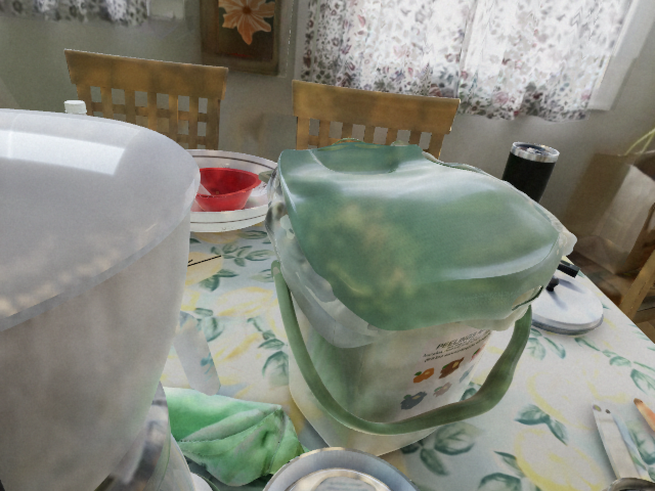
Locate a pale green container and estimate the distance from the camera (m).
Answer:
(298, 262), 0.263 m

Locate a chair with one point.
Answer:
[151,70]

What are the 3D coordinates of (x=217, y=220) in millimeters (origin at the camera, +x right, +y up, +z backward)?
(-172, 39, -642)

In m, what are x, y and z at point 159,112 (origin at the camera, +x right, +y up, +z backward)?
(-0.486, 0.386, -1.183)

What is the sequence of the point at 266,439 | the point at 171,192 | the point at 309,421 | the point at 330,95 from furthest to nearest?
the point at 330,95 → the point at 309,421 → the point at 266,439 → the point at 171,192

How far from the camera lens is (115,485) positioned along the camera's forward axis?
154 mm

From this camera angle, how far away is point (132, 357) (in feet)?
0.355

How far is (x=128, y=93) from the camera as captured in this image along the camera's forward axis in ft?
3.790

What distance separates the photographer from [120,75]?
44.75 inches

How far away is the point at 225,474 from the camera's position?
349 millimetres

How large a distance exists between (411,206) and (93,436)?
23.6 cm

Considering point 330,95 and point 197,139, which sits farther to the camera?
point 197,139

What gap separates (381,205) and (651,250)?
1.504 meters

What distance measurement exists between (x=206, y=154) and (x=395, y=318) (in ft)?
2.505

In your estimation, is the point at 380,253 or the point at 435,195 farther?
the point at 435,195

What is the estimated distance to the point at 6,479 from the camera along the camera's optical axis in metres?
0.090

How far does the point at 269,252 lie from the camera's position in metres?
0.687

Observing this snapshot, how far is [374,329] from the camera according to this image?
244 mm

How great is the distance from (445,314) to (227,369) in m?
0.294
